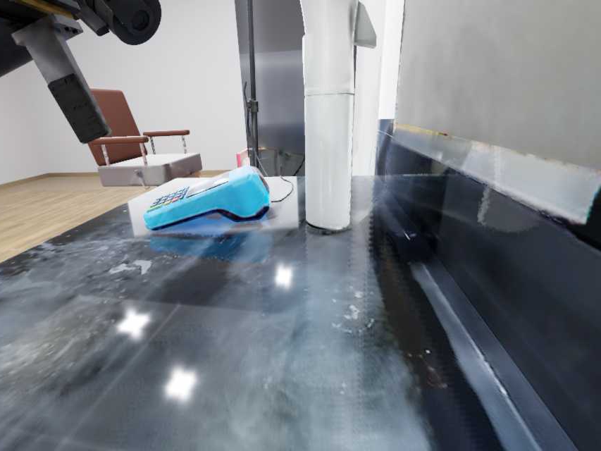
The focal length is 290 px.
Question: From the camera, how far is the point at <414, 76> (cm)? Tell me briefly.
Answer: About 36cm.

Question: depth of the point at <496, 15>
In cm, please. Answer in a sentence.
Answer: I'd say 19cm.

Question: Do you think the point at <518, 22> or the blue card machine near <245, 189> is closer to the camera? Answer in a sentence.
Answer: The closer one is the point at <518, 22>.

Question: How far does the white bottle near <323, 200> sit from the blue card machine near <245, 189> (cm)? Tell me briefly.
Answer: Estimated: 10cm.

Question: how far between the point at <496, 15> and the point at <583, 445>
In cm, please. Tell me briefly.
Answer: roughly 23cm

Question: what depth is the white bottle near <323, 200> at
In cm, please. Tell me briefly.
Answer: Approximately 34cm.

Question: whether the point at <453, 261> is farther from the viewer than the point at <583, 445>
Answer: yes

